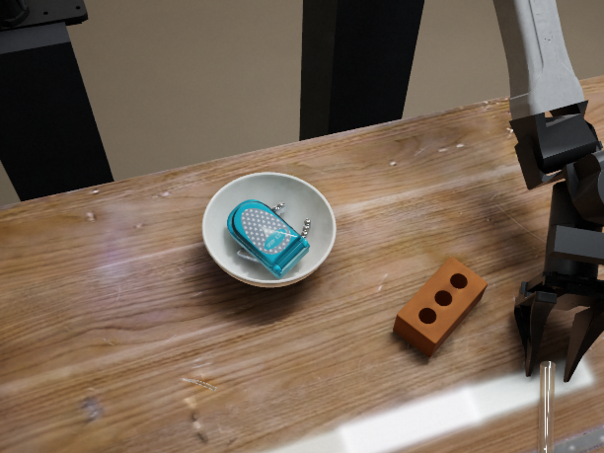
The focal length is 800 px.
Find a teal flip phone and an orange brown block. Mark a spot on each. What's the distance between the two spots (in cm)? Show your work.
Teal flip phone: at (265, 224), depth ≈ 84.0 cm
Orange brown block: at (437, 300), depth ≈ 88.7 cm
Difference across the image ≈ 20.0 cm
Depth difference = 88.7 − 84.0 = 4.7 cm
Distance = √(difference across the image² + depth difference²) = √(20.0² + 4.7²) = 20.5 cm
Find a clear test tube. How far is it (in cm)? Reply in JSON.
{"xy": [549, 439], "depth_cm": 82.9}
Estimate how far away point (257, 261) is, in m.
0.86
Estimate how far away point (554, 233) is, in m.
0.75
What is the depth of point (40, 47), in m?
1.00
